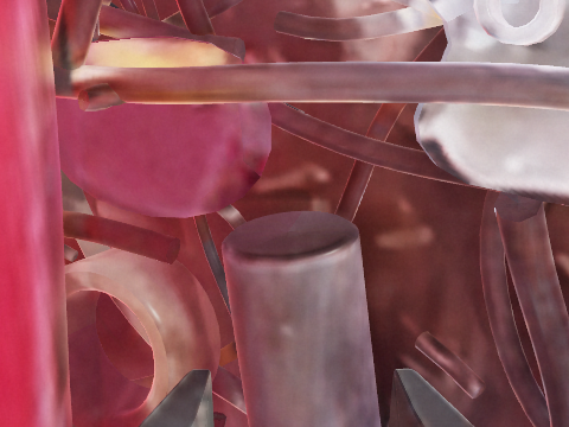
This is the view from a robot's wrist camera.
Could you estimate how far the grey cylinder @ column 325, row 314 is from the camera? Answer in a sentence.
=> The z-distance from the camera to the grey cylinder @ column 325, row 314 is 117 millimeters.
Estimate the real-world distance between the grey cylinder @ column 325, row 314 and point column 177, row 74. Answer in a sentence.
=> The distance from the grey cylinder @ column 325, row 314 to point column 177, row 74 is 45 millimeters.
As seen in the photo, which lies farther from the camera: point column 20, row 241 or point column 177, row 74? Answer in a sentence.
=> Of point column 20, row 241 and point column 177, row 74, the one with the larger depth is point column 177, row 74.
